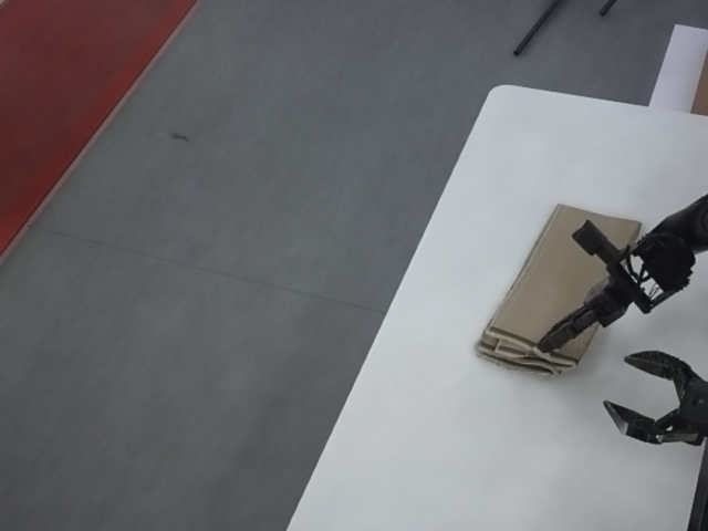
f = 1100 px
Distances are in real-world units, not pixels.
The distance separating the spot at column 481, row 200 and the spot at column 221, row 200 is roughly 141 centimetres.
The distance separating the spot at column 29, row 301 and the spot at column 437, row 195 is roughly 126 centimetres.
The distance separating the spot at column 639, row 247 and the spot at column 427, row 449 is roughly 48 centimetres.
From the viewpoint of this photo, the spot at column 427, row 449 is 183 centimetres away.
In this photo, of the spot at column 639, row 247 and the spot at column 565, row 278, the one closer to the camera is the spot at column 639, row 247.
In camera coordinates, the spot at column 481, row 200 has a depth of 220 centimetres.
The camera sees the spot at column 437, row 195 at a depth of 334 centimetres.
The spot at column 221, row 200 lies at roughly 344 centimetres from the camera.
